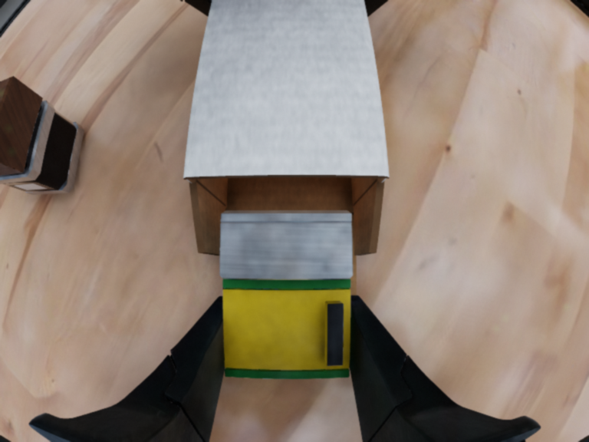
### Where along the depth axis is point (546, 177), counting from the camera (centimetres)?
approximately 14.5 cm

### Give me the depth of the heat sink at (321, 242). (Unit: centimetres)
approximately 9.5 cm

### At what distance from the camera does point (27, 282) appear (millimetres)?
approximately 136 mm

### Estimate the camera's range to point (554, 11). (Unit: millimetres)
approximately 171 mm

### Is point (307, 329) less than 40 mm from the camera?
no

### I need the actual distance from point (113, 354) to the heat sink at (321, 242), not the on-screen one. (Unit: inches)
approximately 5.0 in

